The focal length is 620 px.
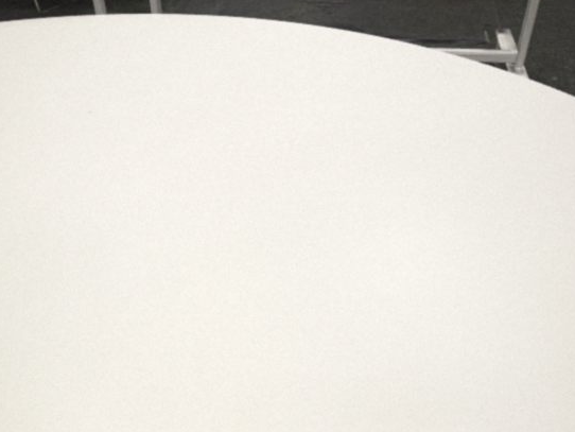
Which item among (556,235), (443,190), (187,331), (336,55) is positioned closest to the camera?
(187,331)

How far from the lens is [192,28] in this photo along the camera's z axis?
0.78m

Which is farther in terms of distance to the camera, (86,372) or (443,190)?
(443,190)

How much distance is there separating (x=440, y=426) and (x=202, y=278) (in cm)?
17.7

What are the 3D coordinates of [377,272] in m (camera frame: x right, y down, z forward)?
(0.060, 0.038, 0.414)

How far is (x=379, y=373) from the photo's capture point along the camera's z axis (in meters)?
0.35

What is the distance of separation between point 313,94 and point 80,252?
29.9 centimetres

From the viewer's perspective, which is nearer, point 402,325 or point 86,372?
point 86,372

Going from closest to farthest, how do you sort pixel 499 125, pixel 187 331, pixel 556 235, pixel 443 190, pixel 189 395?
pixel 189 395 < pixel 187 331 < pixel 556 235 < pixel 443 190 < pixel 499 125

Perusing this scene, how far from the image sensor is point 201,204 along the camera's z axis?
47.7 centimetres

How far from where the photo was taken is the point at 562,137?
1.830ft

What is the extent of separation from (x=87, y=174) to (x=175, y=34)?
1.043 feet

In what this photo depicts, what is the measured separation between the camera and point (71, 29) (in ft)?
2.58

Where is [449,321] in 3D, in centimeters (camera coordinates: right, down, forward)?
(9.8, 6.4, 37.8)

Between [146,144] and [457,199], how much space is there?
10.61 inches

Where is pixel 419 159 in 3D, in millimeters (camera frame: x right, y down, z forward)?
(111, -47, 527)

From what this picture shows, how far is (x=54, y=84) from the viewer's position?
65.3cm

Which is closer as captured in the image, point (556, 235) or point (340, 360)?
point (340, 360)

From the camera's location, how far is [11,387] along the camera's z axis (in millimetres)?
336

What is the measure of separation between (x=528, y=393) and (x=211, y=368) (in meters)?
0.17

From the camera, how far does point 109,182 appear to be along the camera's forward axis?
0.50m

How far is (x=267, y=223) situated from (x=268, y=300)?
0.08 m

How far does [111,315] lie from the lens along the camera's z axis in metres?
0.38
